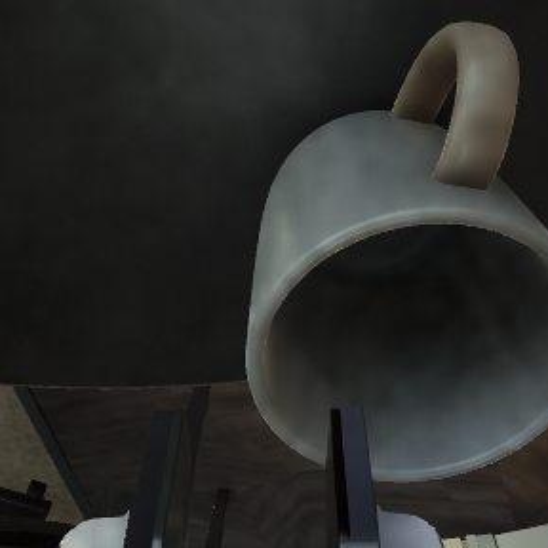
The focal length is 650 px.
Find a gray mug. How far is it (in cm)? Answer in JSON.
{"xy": [486, 320], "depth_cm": 21.8}
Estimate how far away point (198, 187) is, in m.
0.256
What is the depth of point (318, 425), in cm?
19.3
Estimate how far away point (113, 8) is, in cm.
22.2
